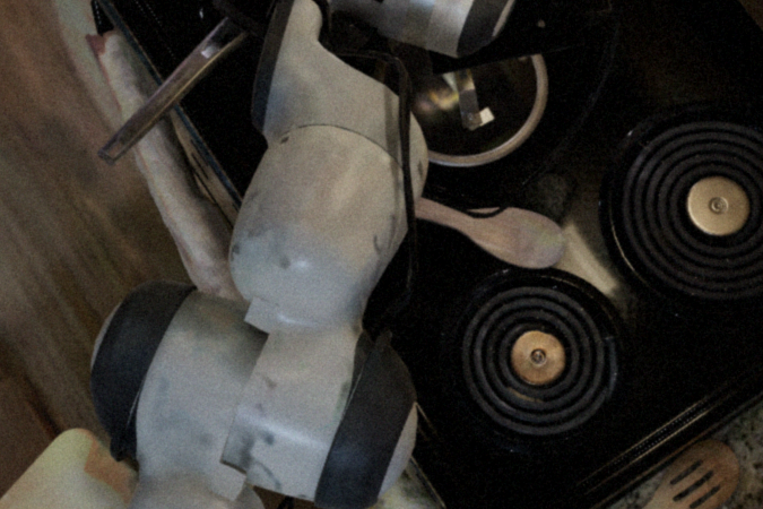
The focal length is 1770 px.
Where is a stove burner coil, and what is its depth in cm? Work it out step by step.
Pixel: (543, 364)
Edges: (527, 286), (538, 435)
Span in pixels = √((538 − 527)² + (435 − 286)²) = 149 px
True span ≈ 14.5 cm
Depth = focal length × true span / span in pixels = 1770 × 14.5 / 149 = 172.2 cm
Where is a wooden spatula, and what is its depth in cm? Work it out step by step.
Pixel: (722, 479)
Edges: (670, 466), (713, 508)
Span in pixels = √((713 − 670)² + (508 − 466)²) = 60 px
True span ≈ 5.7 cm
Depth = focal length × true span / span in pixels = 1770 × 5.7 / 60 = 168.2 cm
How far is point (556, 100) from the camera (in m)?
1.807
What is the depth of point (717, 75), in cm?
181.3
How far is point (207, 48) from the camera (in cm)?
171.5
